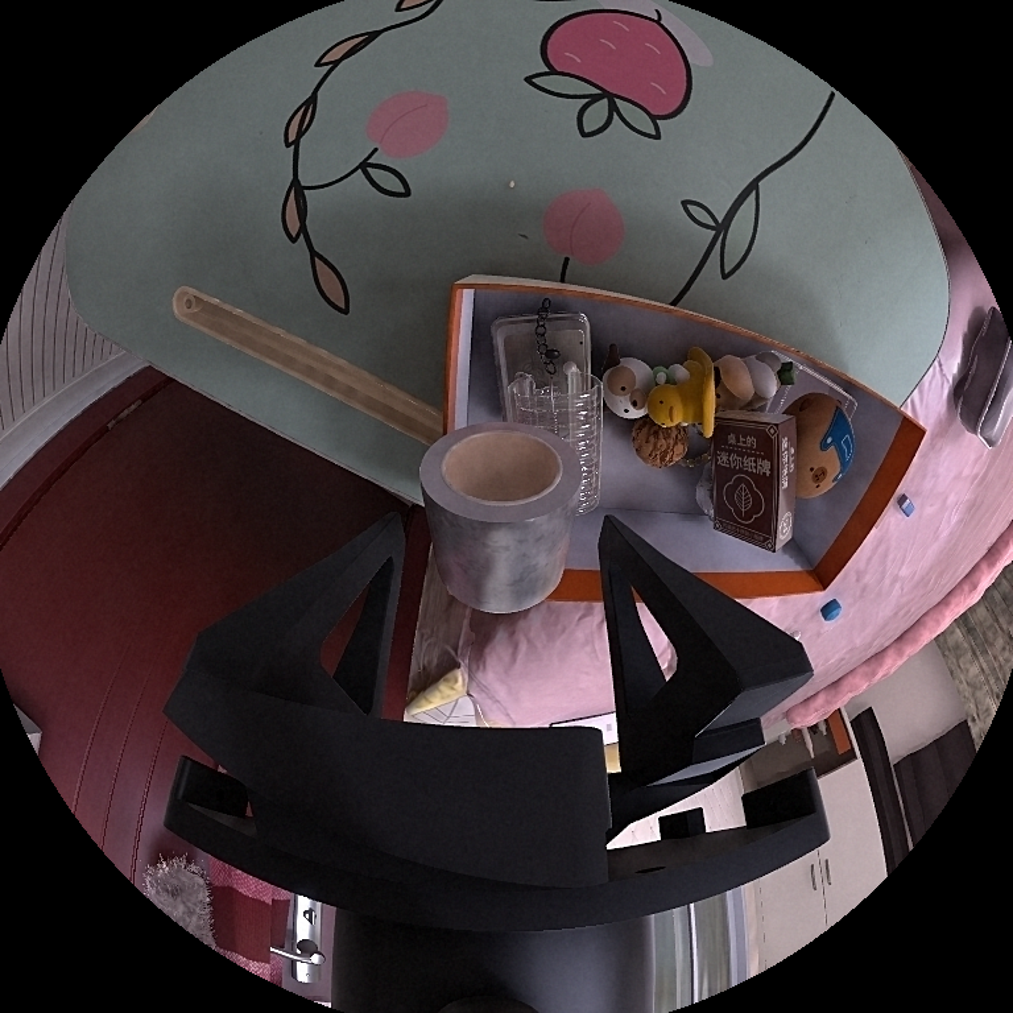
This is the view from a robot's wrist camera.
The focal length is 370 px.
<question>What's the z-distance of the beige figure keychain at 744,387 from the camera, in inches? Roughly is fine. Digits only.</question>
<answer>5</answer>
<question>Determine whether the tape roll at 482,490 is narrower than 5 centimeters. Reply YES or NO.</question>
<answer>YES</answer>
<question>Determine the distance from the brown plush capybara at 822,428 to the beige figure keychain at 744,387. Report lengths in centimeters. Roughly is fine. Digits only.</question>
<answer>4</answer>
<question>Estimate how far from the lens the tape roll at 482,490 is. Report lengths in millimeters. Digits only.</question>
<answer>127</answer>
